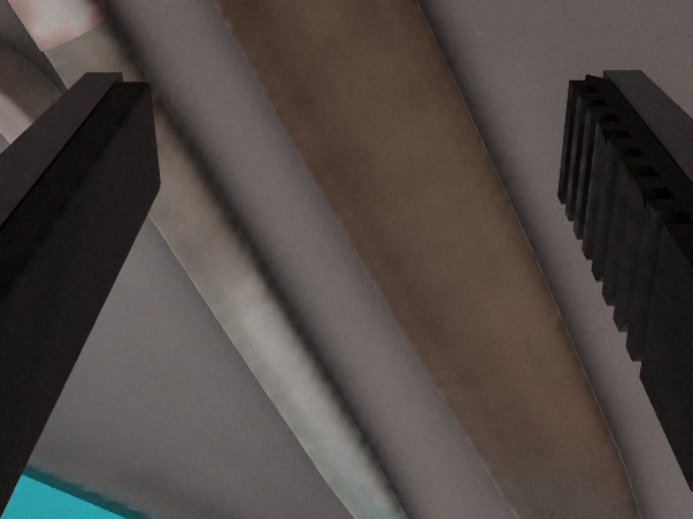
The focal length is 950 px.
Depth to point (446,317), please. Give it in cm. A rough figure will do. The depth is 17 cm.
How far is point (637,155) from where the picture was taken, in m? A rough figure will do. The depth is 0.07 m.
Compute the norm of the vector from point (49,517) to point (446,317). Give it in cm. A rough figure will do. 11 cm
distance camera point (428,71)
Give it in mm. Roughly 143 mm from the viewpoint.
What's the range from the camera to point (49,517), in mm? About 218 mm.
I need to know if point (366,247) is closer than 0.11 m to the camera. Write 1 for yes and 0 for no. 0
